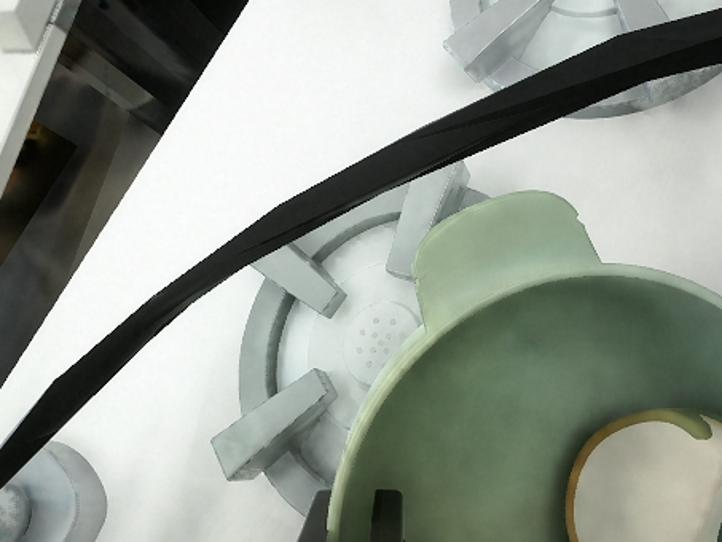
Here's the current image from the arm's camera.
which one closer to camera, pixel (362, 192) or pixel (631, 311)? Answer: pixel (362, 192)
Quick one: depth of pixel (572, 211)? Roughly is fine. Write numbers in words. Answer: fifteen centimetres
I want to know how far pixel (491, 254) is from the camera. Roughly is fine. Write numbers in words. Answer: fifteen centimetres
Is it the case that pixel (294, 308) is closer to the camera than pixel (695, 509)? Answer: no
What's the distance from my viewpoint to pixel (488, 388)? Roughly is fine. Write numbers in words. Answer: twenty centimetres
